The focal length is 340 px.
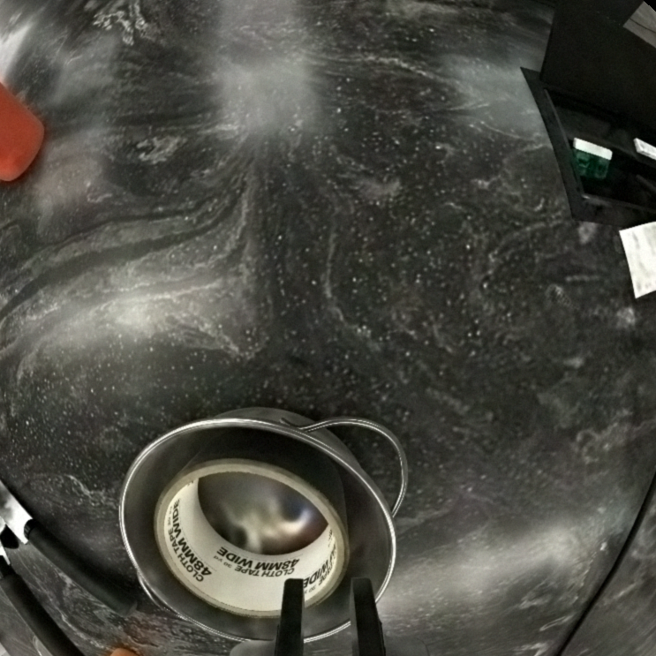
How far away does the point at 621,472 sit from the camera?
0.167 meters

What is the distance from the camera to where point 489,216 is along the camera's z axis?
170mm

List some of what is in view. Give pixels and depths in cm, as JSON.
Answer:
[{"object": "orange cup", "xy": [2, 157], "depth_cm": 13.7}, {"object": "tape", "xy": [260, 576], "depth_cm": 14.0}]

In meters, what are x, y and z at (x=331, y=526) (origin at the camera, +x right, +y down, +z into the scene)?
(0.002, 0.077, 0.115)

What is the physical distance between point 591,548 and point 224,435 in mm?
288

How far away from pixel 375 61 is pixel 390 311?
16.8 cm

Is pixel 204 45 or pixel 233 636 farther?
pixel 204 45

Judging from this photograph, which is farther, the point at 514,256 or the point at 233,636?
the point at 514,256

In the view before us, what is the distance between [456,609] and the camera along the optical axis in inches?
6.45

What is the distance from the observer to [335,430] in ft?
0.547

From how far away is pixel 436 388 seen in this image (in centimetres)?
16.8

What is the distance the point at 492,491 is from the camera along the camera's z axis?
16.6 cm

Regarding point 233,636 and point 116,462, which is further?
point 116,462

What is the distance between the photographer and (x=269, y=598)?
4.84 inches

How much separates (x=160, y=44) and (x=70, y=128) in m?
0.093

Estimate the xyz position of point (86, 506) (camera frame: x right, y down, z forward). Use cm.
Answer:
(-16.5, 11.7, 16.3)

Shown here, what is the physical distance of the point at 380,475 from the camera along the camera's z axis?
166 mm

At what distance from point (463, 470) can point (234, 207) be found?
0.192 m
